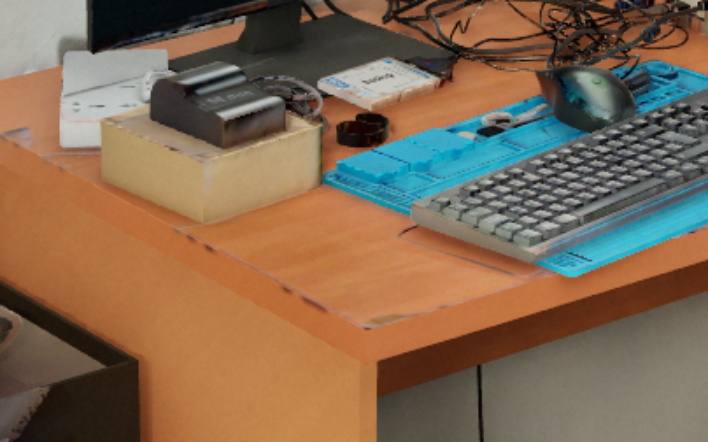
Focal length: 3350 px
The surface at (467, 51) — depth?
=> 3.22 meters.
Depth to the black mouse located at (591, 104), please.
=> 3.02 meters.
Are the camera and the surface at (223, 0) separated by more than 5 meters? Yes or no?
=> No.
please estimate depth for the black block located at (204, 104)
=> 2.86 meters.
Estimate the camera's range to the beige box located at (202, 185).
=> 2.84 meters.
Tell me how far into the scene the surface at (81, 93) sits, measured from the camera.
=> 3.06 meters.
